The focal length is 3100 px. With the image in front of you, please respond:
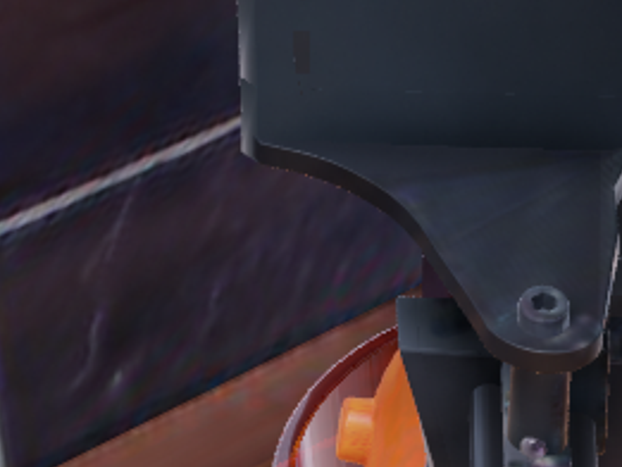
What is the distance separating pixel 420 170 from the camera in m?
0.353

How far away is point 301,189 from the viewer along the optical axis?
1.639ft

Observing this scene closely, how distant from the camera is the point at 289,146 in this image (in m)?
0.356

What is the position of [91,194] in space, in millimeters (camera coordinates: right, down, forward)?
(-33, -6, 472)

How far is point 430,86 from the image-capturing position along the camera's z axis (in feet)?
1.155

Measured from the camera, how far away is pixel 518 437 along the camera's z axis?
0.340 m

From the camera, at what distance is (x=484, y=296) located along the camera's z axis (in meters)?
0.335

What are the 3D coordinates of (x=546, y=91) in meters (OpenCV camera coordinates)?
(0.027, -0.016, 0.352)

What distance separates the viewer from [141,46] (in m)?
0.465

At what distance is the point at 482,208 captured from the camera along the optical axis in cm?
34.8

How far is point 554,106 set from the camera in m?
0.353

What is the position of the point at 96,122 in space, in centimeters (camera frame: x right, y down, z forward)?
(-3.2, -1.7, 46.6)
